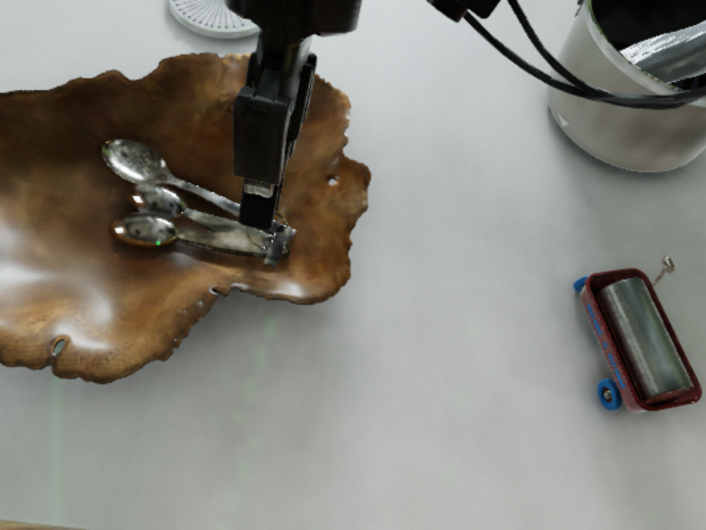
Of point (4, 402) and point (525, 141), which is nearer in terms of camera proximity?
point (4, 402)

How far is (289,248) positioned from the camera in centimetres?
43.8

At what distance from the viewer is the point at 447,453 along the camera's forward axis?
1.391 ft

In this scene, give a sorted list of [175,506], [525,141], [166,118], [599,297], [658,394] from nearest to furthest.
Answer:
[175,506]
[658,394]
[599,297]
[166,118]
[525,141]

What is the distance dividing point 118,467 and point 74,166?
0.719 ft

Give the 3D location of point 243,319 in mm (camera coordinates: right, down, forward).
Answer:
(-77, 39, 448)

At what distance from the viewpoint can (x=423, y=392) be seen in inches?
17.40

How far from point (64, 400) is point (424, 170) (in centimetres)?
32.3

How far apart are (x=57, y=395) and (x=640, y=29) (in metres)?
0.593

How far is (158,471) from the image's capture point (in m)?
0.393

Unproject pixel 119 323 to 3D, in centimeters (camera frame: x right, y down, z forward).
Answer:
(-14.6, 3.7, 39.8)

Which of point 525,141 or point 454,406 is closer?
point 454,406

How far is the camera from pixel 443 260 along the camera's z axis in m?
0.496

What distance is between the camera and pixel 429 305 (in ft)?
1.560

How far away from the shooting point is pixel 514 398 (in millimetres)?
450

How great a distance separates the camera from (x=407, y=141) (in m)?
0.549

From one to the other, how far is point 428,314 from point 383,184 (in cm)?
11.8
